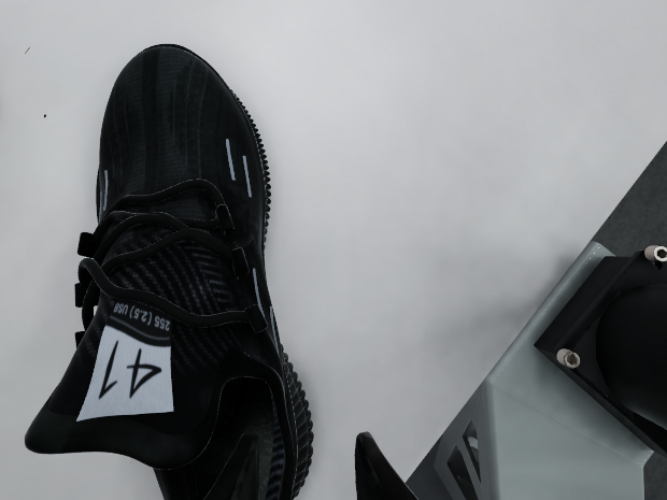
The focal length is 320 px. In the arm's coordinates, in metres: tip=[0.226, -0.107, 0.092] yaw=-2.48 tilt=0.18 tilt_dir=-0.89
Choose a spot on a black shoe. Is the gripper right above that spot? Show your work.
Black shoe: at (202, 201)
Where the gripper would land: (303, 374)
Gap right in the picture: about -0.046 m
Gap up in the picture: about 0.098 m
Picture right, in the arm's axes = (cos(yaw), sin(yaw)) = (cos(-2.48), sin(-2.48)) = (-0.789, -0.614)
Picture up, in the arm's axes = (-sin(yaw), cos(yaw)) = (0.614, -0.789)
Move = gap right * picture right + gap up * picture up = -0.046 * (-0.789, -0.614) + 0.098 * (0.614, -0.789) = (0.096, -0.049) m
Target = tip + move = (0.226, -0.107) + (0.096, -0.049) = (0.322, -0.156) m
Length of the move = sqrt(0.096^2 + (-0.049)^2) = 0.108 m
Lined up (within 0.02 m)? 0.108 >= 0.02, so no
